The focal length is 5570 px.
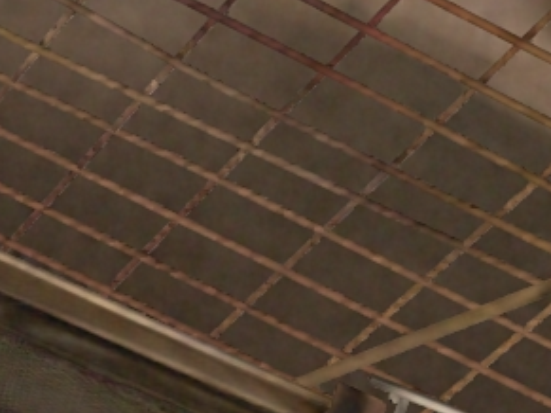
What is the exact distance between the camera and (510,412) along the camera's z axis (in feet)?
10.446

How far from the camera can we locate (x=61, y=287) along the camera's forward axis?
2185mm

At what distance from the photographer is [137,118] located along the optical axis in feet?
10.387

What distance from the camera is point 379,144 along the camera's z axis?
10.539 ft

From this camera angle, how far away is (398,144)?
3.216 metres

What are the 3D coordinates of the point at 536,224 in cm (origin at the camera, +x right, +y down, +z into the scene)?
(15.2, 1.0, 322.9)

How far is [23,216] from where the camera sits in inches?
122.93

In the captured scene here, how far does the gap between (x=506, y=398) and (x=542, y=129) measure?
0.170 m

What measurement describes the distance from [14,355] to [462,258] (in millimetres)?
997

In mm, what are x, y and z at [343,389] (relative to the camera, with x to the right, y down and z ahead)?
(27, 71, 2176)

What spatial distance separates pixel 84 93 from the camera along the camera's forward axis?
10.367ft

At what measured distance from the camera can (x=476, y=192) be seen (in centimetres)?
322.3

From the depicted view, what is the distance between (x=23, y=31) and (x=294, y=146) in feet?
0.558

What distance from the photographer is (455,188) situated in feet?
10.562

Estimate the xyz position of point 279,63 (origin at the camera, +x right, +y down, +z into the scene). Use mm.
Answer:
(2, -82, 3208)
